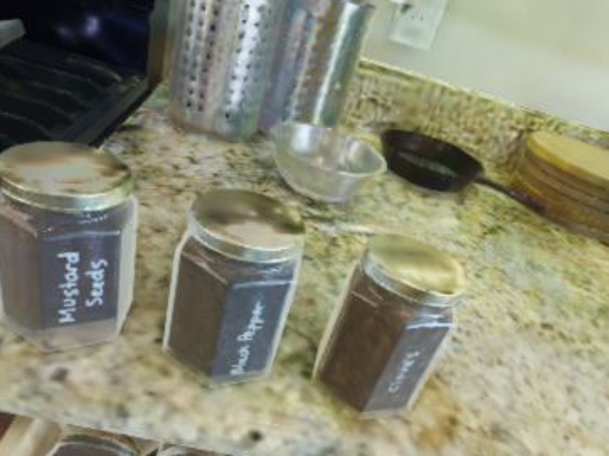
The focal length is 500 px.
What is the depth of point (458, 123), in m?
0.81
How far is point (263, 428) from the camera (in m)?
0.29
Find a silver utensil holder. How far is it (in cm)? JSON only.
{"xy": [224, 83], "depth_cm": 58.1}
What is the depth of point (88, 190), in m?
0.25
